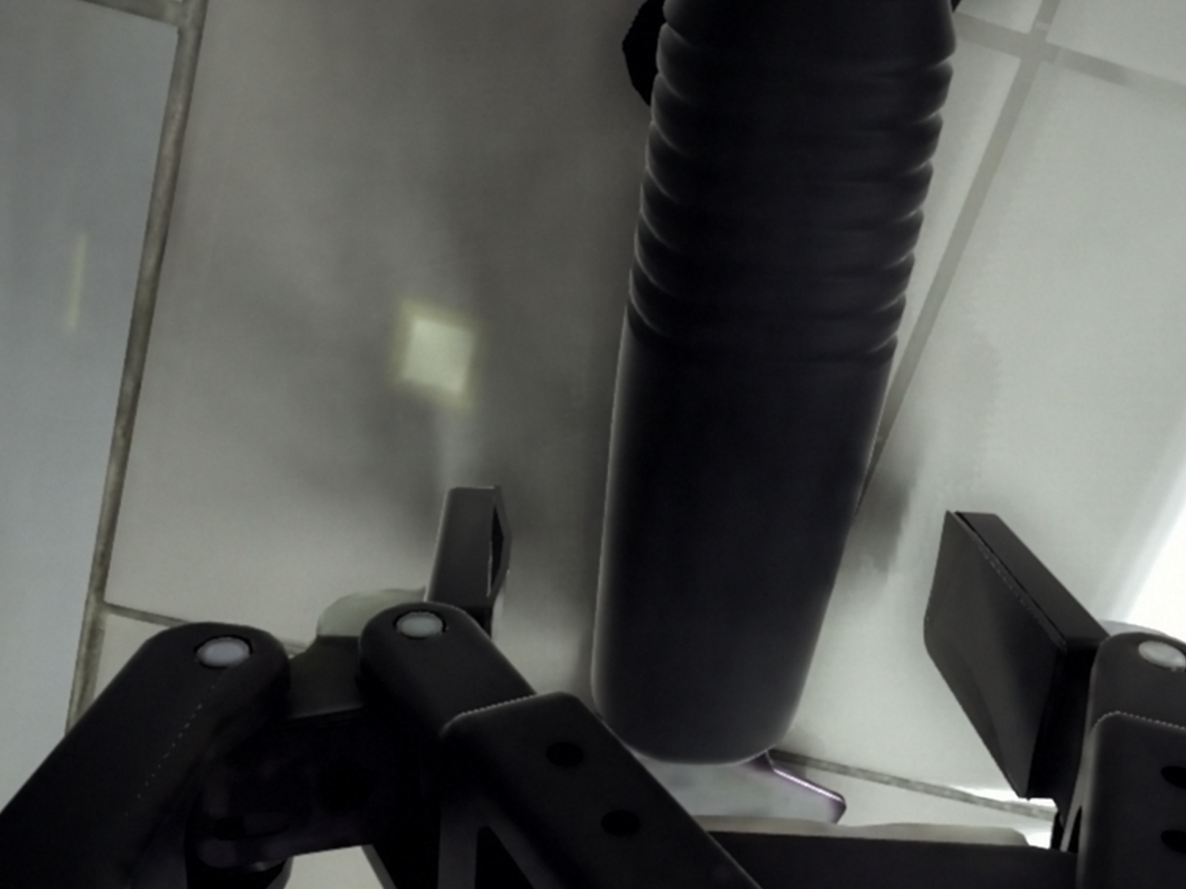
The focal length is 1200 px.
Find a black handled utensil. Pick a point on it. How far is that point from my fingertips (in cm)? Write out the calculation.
Where the fingertips would meet: pixel (713, 544), depth ≈ 17.2 cm
Black handled utensil: pixel (750, 80), depth ≈ 10.7 cm
Forward = object depth − fingertip depth = 10.7 − 17.2 = -6.5 cm
Right of the fingertips ≈ -0.4 cm
Down from the fingertips ≈ -4.7 cm
Distance = √(forward² + right² + down²) = √((-6.5)² + (-0.4)² + (-4.7)²) = 8.0 cm
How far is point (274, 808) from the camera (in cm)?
11.3
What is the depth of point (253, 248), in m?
0.159
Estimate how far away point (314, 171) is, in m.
0.156
